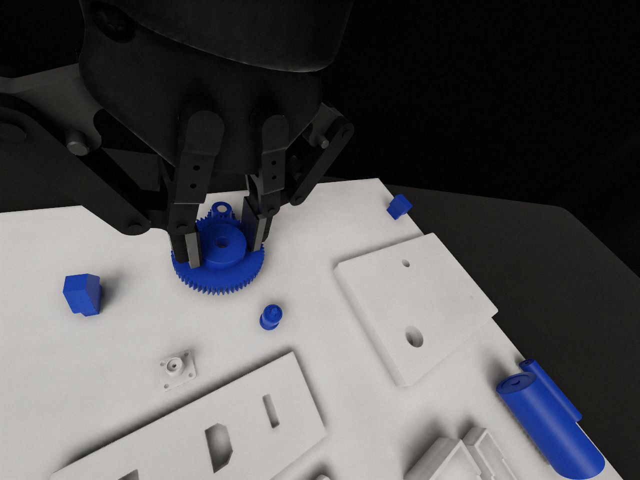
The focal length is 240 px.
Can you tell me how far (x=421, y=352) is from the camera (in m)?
0.187

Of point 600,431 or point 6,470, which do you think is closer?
point 6,470

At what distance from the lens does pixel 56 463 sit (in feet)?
0.350

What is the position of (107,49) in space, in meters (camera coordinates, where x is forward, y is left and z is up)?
(0.062, 0.056, 0.050)

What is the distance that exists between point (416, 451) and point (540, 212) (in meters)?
0.564

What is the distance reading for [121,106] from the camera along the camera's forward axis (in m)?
0.072

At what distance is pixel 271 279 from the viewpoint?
0.640 feet

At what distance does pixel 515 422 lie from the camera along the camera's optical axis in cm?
19.4

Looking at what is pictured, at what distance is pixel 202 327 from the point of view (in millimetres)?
158

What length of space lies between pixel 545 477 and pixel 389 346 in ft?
0.490

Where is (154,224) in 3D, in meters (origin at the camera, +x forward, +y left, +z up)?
(0.115, 0.081, 0.007)

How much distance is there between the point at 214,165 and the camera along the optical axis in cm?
10.3

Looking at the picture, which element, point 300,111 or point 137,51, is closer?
point 137,51

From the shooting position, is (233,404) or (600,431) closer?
(233,404)

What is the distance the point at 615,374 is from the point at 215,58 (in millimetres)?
487

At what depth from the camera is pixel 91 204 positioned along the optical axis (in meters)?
0.088

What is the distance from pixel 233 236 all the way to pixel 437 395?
0.653 feet
